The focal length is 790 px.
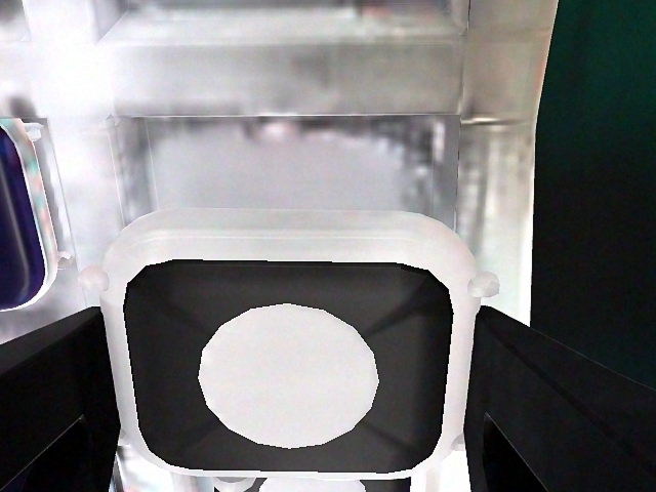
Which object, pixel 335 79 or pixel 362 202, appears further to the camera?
pixel 362 202

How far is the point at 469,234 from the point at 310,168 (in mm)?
28

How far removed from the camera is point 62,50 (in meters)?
0.109

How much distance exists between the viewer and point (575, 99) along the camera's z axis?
16.7cm

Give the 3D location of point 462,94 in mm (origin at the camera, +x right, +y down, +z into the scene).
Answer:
(19, -21, 109)

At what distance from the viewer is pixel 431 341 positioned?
0.090m

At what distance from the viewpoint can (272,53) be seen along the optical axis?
0.353 ft

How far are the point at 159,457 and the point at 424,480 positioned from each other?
0.069 metres

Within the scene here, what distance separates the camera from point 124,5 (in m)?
0.115

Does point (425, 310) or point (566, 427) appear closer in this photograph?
point (566, 427)

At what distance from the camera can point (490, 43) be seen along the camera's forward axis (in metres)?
0.105

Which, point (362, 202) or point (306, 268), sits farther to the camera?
point (362, 202)

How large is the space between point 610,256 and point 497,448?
0.111 m

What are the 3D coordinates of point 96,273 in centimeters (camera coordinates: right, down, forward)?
(-2.6, 0.3, 8.9)

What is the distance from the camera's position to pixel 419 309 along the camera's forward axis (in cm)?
8.8

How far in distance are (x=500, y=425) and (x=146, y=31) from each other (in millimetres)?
72

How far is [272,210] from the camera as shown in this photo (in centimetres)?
8.9
